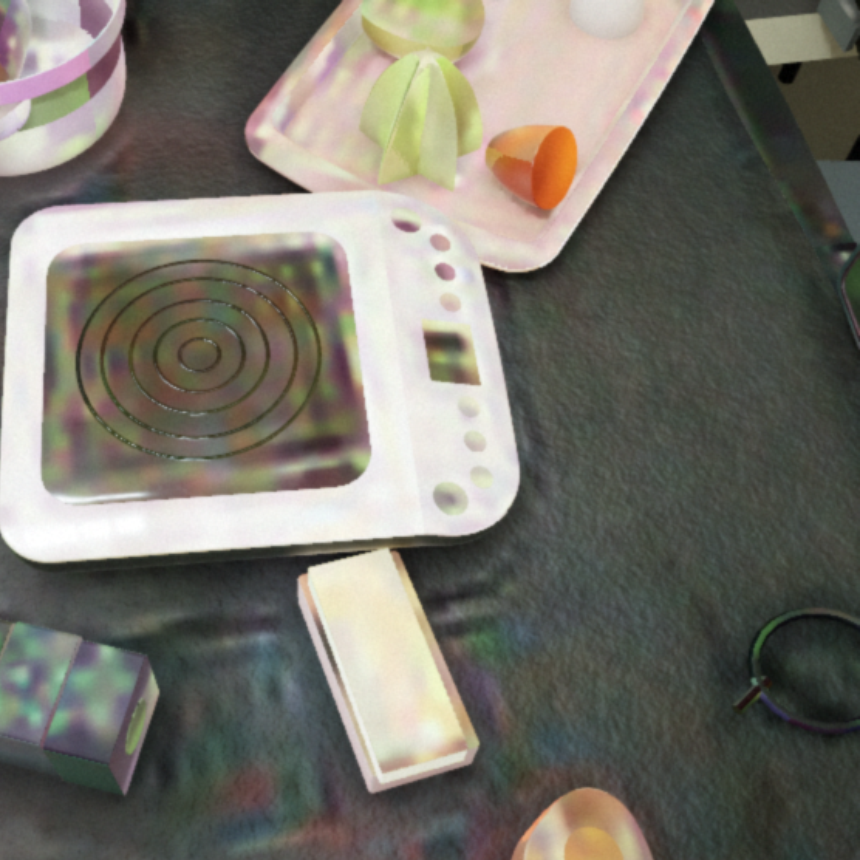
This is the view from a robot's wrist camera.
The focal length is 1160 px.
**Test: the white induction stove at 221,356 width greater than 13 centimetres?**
yes

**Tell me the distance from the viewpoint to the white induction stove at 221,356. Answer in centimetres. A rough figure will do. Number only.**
42

